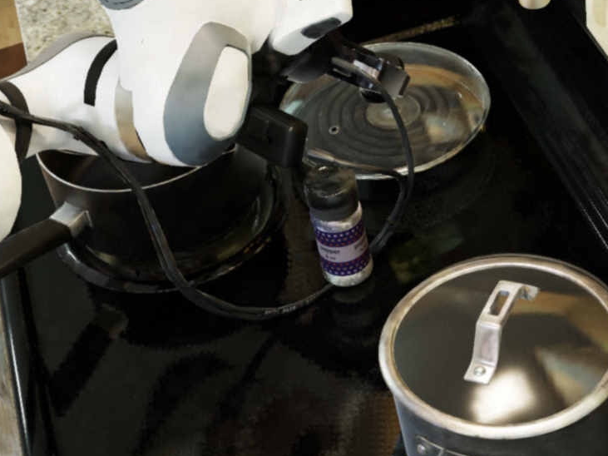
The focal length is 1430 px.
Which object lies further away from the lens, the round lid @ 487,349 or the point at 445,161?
the point at 445,161
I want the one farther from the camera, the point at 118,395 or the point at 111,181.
the point at 111,181
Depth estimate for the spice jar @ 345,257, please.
4.0 ft
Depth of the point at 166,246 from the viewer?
3.7 ft
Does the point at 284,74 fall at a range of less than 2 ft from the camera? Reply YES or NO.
NO
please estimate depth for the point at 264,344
4.0 ft
